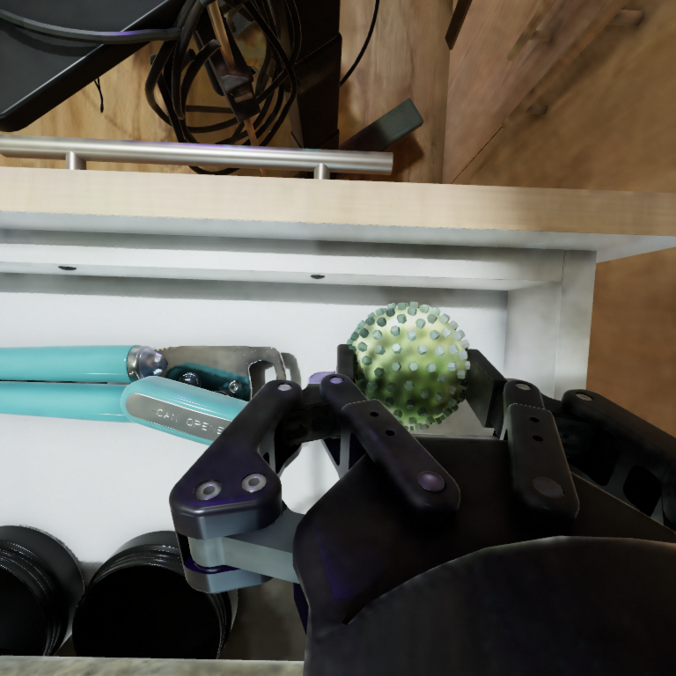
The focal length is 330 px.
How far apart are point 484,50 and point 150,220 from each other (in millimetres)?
751

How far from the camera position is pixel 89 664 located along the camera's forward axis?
0.432 ft

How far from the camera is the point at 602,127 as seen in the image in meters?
0.33

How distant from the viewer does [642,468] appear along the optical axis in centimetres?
9.9

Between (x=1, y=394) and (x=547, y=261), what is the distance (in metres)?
0.32

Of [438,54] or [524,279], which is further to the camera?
[438,54]

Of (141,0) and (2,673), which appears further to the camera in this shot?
(141,0)

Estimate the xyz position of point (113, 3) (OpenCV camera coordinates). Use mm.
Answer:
(-133, -199, 198)

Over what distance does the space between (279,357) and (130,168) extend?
100.6 cm

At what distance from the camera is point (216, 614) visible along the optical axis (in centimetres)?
20.3

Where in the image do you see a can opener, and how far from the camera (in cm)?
(177, 398), 17.4 cm

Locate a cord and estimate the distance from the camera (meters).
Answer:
(166, 35), 0.208 meters

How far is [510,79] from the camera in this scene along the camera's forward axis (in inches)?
20.03

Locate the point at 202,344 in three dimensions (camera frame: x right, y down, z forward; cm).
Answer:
(-9.0, 0.4, 22.1)

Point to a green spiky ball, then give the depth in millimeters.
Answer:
[419,374], 148 millimeters

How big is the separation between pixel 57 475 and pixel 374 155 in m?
0.29

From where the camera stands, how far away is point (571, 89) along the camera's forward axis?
1.224 ft

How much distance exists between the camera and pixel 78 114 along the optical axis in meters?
0.90

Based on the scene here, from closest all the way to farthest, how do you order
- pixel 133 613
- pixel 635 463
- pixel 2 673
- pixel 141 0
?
pixel 635 463
pixel 2 673
pixel 141 0
pixel 133 613

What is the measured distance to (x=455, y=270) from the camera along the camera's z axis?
0.551ft
